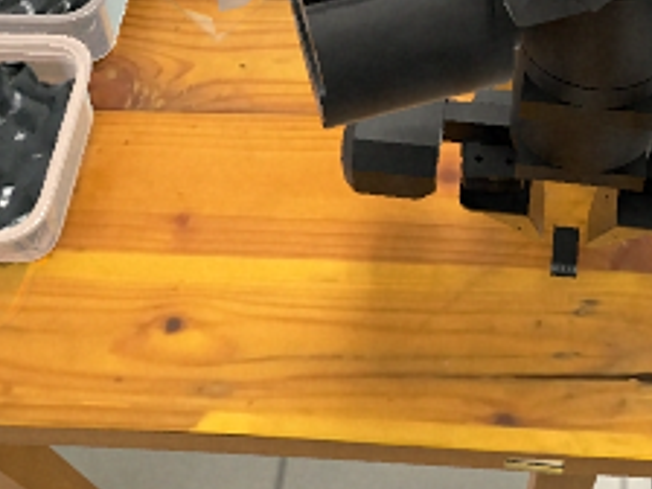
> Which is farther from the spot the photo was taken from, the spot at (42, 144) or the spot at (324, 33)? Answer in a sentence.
Comparing the spot at (324, 33) and the spot at (42, 144), the more distant object is the spot at (42, 144).
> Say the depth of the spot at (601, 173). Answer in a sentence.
The distance between the camera and the spot at (601, 173) comes out to 37.6 cm.
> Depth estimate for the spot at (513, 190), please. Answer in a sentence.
The distance between the camera and the spot at (513, 190) comes out to 41.4 cm.
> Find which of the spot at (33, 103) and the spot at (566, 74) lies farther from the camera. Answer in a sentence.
Of the spot at (33, 103) and the spot at (566, 74), the one sitting further away is the spot at (33, 103).
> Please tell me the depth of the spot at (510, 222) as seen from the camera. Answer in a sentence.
The spot at (510, 222) appears at a camera distance of 43.3 cm.
